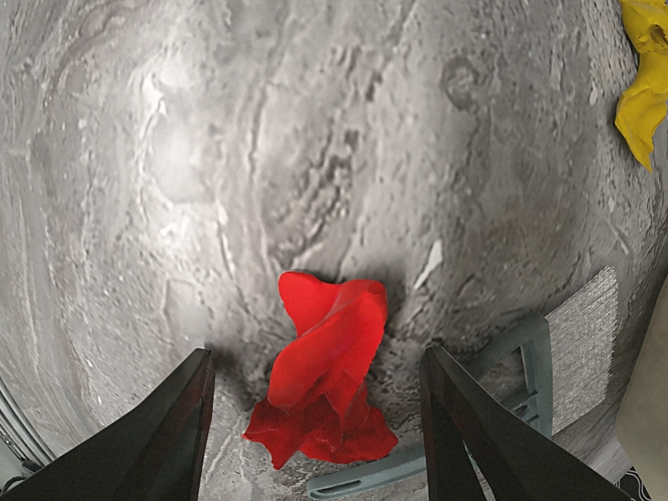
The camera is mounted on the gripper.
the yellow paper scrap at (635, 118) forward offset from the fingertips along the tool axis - 0.015m.
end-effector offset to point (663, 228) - Right 0.160m / up 0.043m / forward 0.009m.
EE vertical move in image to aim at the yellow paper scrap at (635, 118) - Up.
